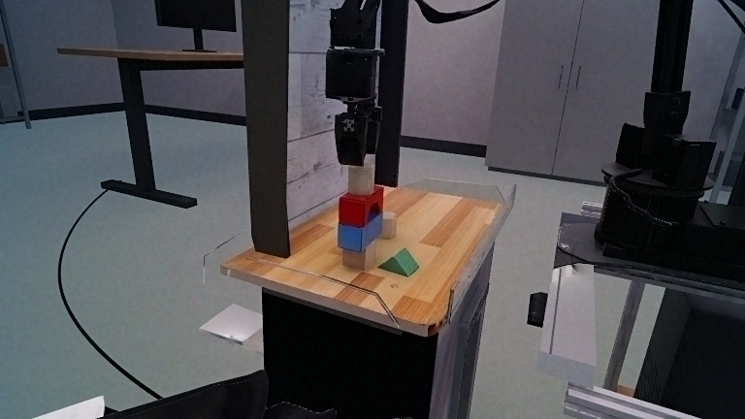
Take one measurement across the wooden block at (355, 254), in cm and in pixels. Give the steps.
Physical size ≈ 4.0 cm
Edge pixels: (342, 254), (376, 254)
Size in the image = 376 − 342 = 34 px
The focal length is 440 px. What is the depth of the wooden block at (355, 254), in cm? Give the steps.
Distance = focal length × physical size / size in the image = 440 × 4.0 / 34 = 51.8 cm
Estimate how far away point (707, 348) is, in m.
0.58
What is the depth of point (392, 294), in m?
0.45
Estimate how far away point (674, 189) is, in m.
0.43
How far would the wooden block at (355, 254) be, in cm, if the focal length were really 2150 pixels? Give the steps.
Distance = focal length × physical size / size in the image = 2150 × 4.0 / 34 = 252.9 cm
